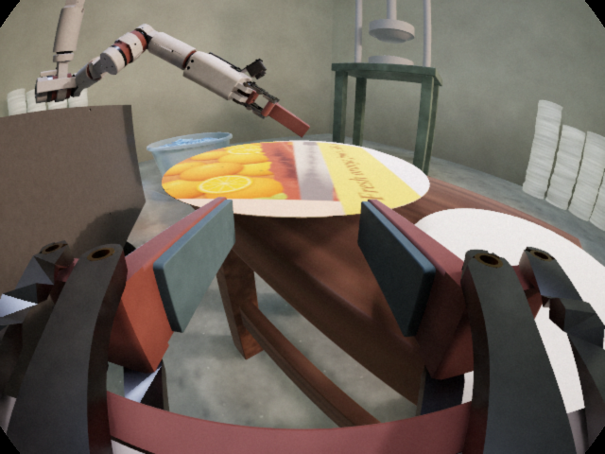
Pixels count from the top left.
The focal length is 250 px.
Operator: Given the spot at column 54, row 168 and the spot at column 387, row 285, return the one farther from the camera. Answer in JSON.
Robot: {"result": "spot at column 54, row 168"}
Operator: I'd like the distance from the camera to the spot at column 267, row 111. Measure in m. Answer in JSON.
Robot: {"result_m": 0.324}
Operator: Tell me the distance from the camera to the spot at column 214, row 210. Measure in m. Answer in JSON.
Robot: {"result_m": 0.085}
Operator: Checking: how far is the spot at column 214, row 210 from the spot at column 267, row 111 (m)? Answer in JSON.
Robot: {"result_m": 0.287}
Operator: Which of the spot at column 125, row 112 or the spot at column 232, row 191 is the shorter distance from the camera? Answer in JSON.
Robot: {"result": "spot at column 232, row 191"}
Operator: How far off is the spot at column 41, row 121 from whoever took this picture (m)? Answer in JSON.
Robot: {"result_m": 0.104}
Operator: What is the direct line distance between the spot at column 54, row 168 and the spot at column 387, row 285 (m)? Answer in JSON.
Robot: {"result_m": 0.249}
